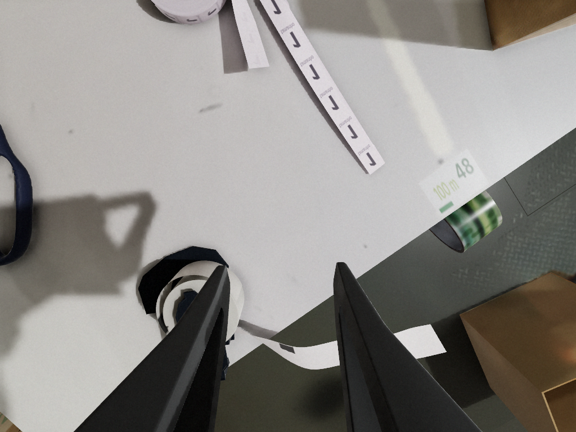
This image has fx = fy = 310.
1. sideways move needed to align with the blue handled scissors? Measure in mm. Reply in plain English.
The side-to-side move that centers the gripper on the blue handled scissors is 215 millimetres left.
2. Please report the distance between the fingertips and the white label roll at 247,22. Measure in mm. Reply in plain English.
The white label roll at 247,22 sits 188 millimetres from the gripper's fingertips.
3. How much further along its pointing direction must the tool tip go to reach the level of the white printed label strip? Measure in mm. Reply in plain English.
To be level with the white printed label strip, the gripper must still advance 165 millimetres.
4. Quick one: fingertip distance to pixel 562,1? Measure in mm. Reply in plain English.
The straight-line distance between the gripper tips and pixel 562,1 is 215 millimetres.
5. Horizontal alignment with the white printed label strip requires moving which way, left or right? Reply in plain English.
The white printed label strip lies to the gripper's right.
